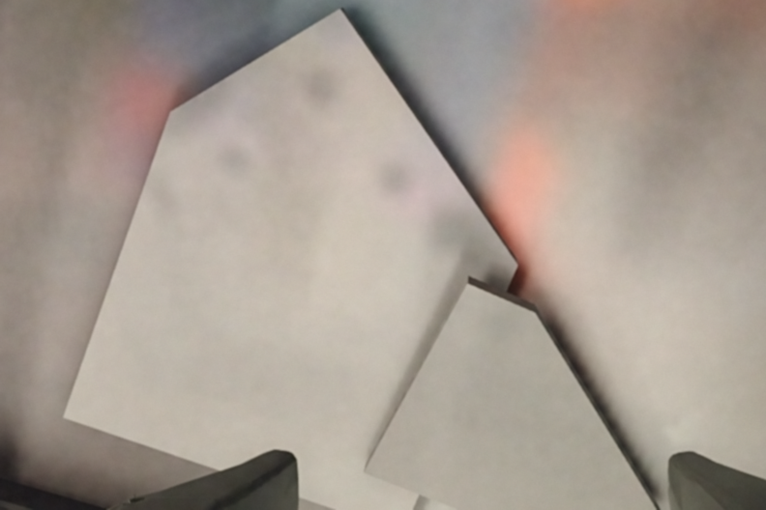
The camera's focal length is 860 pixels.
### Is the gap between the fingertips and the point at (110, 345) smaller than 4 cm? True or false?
false

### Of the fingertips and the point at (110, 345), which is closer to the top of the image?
the point at (110, 345)

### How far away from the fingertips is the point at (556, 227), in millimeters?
50 mm

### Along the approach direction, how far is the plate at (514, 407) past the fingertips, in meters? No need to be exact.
0.03 m

